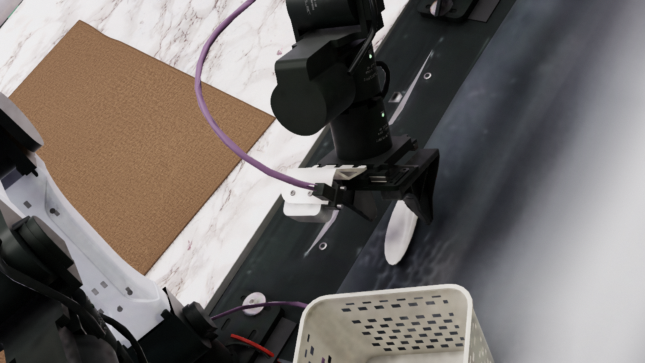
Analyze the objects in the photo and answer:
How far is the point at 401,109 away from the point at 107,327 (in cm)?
58.0

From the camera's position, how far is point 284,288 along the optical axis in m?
1.205

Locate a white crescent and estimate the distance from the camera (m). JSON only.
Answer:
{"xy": [395, 248], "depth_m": 1.152}

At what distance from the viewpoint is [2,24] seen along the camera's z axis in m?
1.771

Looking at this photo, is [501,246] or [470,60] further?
[470,60]

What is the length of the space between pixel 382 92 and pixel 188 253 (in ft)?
1.113

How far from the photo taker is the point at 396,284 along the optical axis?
3.750 feet

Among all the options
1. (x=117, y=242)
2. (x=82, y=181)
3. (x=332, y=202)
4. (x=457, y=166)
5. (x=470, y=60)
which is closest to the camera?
(x=332, y=202)

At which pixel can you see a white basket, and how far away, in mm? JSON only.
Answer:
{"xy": [328, 330], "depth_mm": 1060}

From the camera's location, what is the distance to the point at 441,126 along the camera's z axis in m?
1.239

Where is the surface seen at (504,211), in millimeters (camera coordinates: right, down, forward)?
(189, 31, 1136)

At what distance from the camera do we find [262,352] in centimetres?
115.8

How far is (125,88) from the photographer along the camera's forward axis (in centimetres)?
152.7

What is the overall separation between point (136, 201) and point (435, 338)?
49.3cm

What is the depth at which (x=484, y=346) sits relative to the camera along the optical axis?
0.997 m

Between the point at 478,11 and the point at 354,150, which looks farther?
the point at 478,11

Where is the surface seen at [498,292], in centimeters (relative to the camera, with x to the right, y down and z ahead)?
(17.4, 11.0, 108.4)

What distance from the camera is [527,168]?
115.4 cm

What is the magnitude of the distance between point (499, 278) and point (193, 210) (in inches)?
16.34
